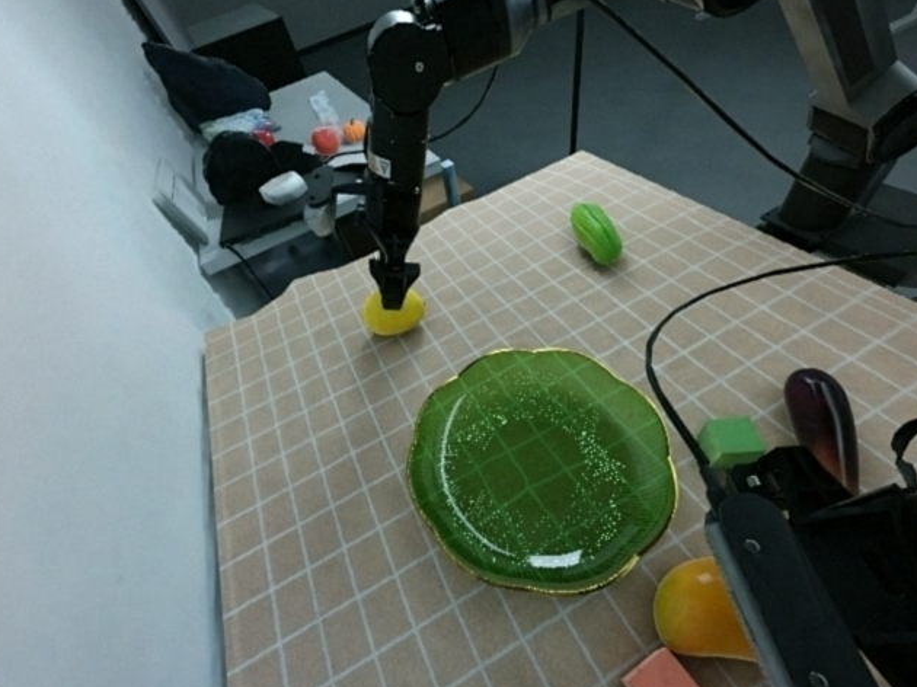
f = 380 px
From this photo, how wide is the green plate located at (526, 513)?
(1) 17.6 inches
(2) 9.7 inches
(2)
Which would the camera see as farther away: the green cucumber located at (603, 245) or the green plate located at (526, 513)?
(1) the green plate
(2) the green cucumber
(2)
